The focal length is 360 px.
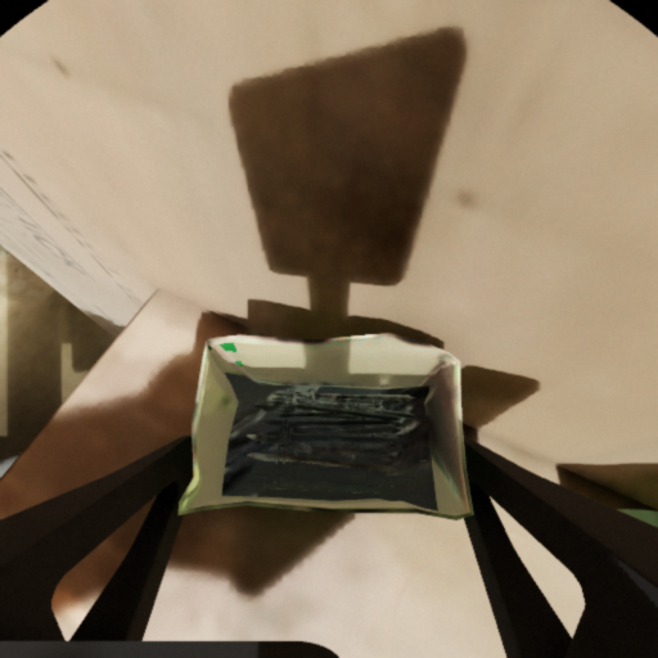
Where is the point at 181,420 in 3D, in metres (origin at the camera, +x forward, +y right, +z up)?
(0.176, -0.071, -0.044)

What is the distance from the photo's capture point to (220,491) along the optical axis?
123 mm

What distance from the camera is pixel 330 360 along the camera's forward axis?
4.75 inches

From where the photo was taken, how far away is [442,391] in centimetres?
11.6

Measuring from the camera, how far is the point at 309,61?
64 mm

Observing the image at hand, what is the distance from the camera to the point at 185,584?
5.74 inches

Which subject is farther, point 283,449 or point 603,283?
point 283,449

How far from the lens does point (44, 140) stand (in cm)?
12.9

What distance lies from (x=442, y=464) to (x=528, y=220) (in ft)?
0.257

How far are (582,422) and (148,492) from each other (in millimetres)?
138

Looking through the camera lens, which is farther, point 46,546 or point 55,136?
point 55,136

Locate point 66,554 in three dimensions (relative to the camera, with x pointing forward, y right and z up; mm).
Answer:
(67, -49, -42)

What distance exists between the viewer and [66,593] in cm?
14.5

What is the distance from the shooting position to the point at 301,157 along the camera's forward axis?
0.083 metres

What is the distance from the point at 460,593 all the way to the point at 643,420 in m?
0.095

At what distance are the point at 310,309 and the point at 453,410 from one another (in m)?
0.067

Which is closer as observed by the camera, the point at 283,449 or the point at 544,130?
the point at 544,130
